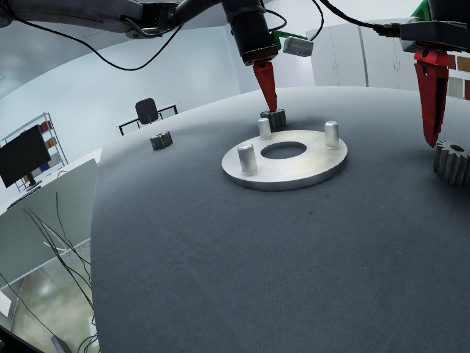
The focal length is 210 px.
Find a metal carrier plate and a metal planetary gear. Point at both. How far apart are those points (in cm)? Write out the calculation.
Metal carrier plate: pixel (283, 174), depth ≈ 16.8 cm
Metal planetary gear: pixel (158, 139), depth ≈ 36.8 cm
Offset across the image ≈ 19.7 cm
Depth offset = 36.8 - 16.8 = 20.0 cm
Distance = sqrt(offset across the image^2 + depth offset^2) = sqrt(19.7^2 + 20.0^2) = 28.1 cm
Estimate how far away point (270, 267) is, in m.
0.10
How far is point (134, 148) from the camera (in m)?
0.46
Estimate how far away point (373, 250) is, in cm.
8.8
